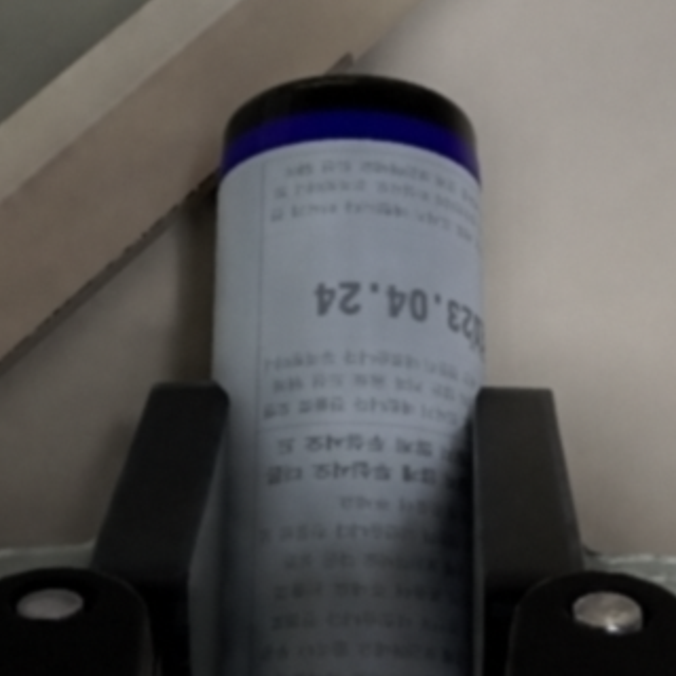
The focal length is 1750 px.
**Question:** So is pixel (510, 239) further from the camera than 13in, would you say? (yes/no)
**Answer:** no

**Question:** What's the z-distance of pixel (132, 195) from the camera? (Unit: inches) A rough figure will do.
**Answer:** 7in

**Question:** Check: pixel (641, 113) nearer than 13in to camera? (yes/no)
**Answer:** yes

